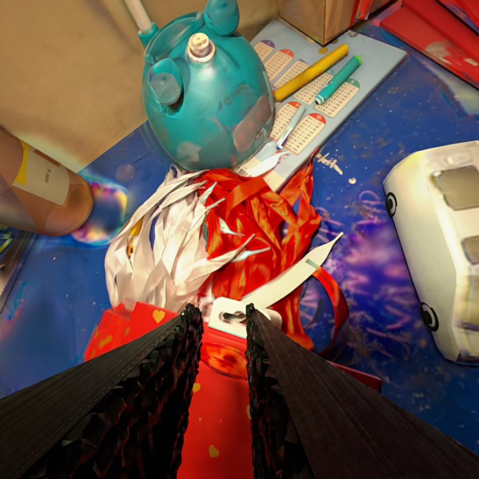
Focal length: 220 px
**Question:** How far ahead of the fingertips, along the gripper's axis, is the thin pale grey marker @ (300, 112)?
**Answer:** 21.6 cm

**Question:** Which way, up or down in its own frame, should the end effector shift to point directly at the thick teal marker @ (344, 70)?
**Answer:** Up

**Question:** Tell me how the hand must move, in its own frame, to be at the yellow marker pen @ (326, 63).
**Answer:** Right by 11.0 cm, up by 18.3 cm, forward by 23.6 cm

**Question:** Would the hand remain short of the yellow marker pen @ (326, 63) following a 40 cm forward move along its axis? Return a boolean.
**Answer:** False

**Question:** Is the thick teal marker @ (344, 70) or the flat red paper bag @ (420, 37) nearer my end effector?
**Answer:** The thick teal marker

